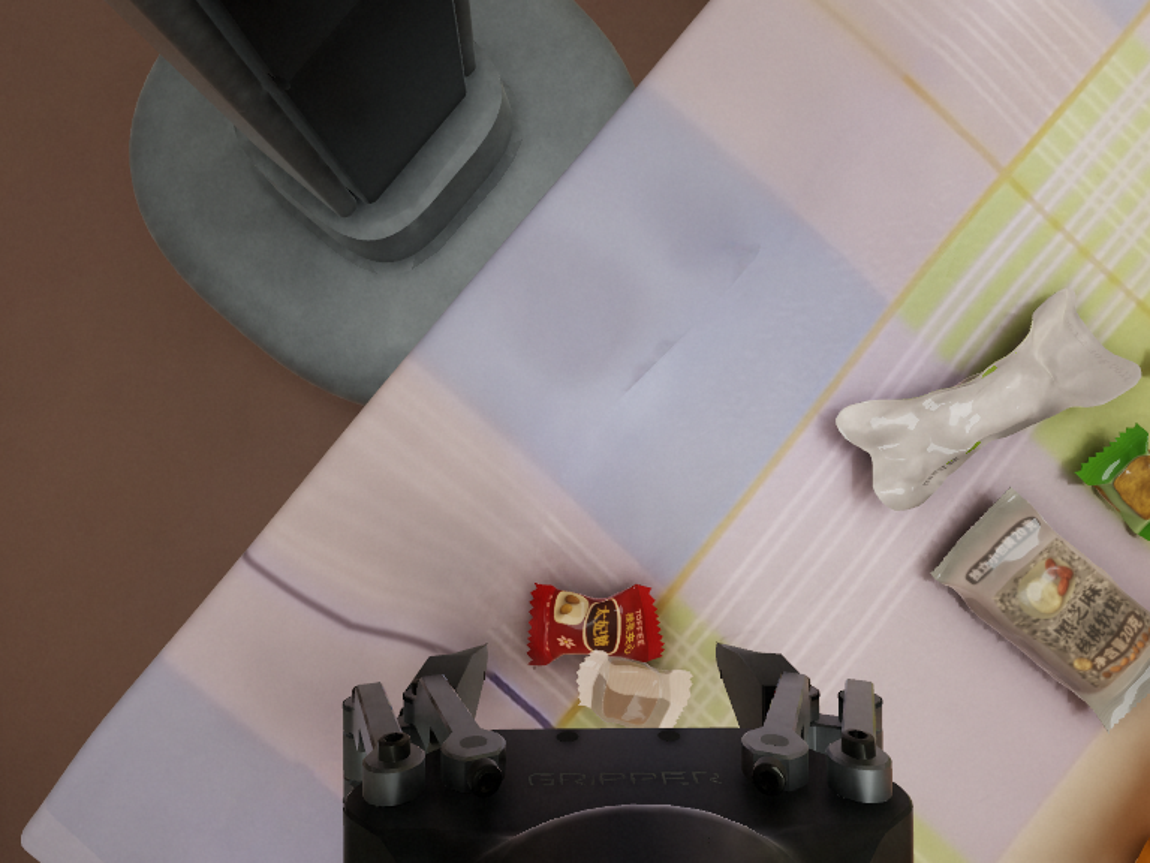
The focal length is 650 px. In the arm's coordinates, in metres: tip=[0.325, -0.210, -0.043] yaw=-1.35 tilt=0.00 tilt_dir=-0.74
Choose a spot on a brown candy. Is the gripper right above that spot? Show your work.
Brown candy: pixel (617, 677)
Where the gripper would land: (598, 635)
Error right in the picture ≈ 0.006 m
Error up in the picture ≈ -0.017 m
Picture right, in the arm's axes = (cos(yaw), sin(yaw)) = (cos(-1.35), sin(-1.35)) = (0.219, -0.976)
Picture up, in the arm's axes = (-sin(yaw), cos(yaw)) = (0.976, 0.219)
Move = error right × picture right + error up × picture up = 0.006 × (0.219, -0.976) + (-0.017) × (0.976, 0.219) = (-0.015, -0.010) m
Goal = tip + move = (0.325, -0.210) + (-0.015, -0.010) = (0.310, -0.220) m
Length of the move = √((-0.015)² + (-0.010)²) = 0.018 m
Lined up (within 0.02 m)? 0.018 < 0.02, so yes
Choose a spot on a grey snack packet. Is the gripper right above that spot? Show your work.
Grey snack packet: pixel (1072, 634)
Where the gripper would land: (598, 635)
Error right in the picture ≈ 0.168 m
Error up in the picture ≈ 0.000 m
Picture right, in the arm's axes = (cos(yaw), sin(yaw)) = (cos(-1.35), sin(-1.35)) = (0.219, -0.976)
Picture up, in the arm's axes = (-sin(yaw), cos(yaw)) = (0.976, 0.219)
Move = error right × picture right + error up × picture up = 0.168 × (0.219, -0.976) + 0.000 × (0.976, 0.219) = (0.037, -0.164) m
Goal = tip + move = (0.325, -0.210) + (0.037, -0.164) = (0.362, -0.374) m
Length of the move = √(0.037² + (-0.164)²) = 0.168 m
Lined up (within 0.02 m)? 0.168 ≥ 0.02, so no
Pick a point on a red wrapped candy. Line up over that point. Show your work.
Red wrapped candy: pixel (569, 616)
Where the gripper would land: (598, 635)
Error right in the picture ≈ -0.011 m
Error up in the picture ≈ 0.007 m
Picture right, in the arm's axes = (cos(yaw), sin(yaw)) = (cos(-1.35), sin(-1.35)) = (0.219, -0.976)
Picture up, in the arm's axes = (-sin(yaw), cos(yaw)) = (0.976, 0.219)
Move = error right × picture right + error up × picture up = -0.011 × (0.219, -0.976) + 0.007 × (0.976, 0.219) = (0.004, 0.012) m
Goal = tip + move = (0.325, -0.210) + (0.004, 0.012) = (0.329, -0.198) m
Length of the move = √(0.004² + 0.012²) = 0.013 m
Lined up before moving (within 0.02 m)? 0.013 < 0.02, so yes
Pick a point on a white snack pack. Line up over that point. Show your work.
White snack pack: pixel (1066, 361)
Where the gripper would land: (598, 635)
Error right in the picture ≈ 0.179 m
Error up in the picture ≈ 0.098 m
Picture right, in the arm's axes = (cos(yaw), sin(yaw)) = (cos(-1.35), sin(-1.35)) = (0.219, -0.976)
Picture up, in the arm's axes = (-sin(yaw), cos(yaw)) = (0.976, 0.219)
Move = error right × picture right + error up × picture up = 0.179 × (0.219, -0.976) + 0.098 × (0.976, 0.219) = (0.135, -0.153) m
Goal = tip + move = (0.325, -0.210) + (0.135, -0.153) = (0.460, -0.363) m
Length of the move = √(0.135² + (-0.153)²) = 0.204 m
Lined up before moving (within 0.02 m)? 0.204 ≥ 0.02, so no
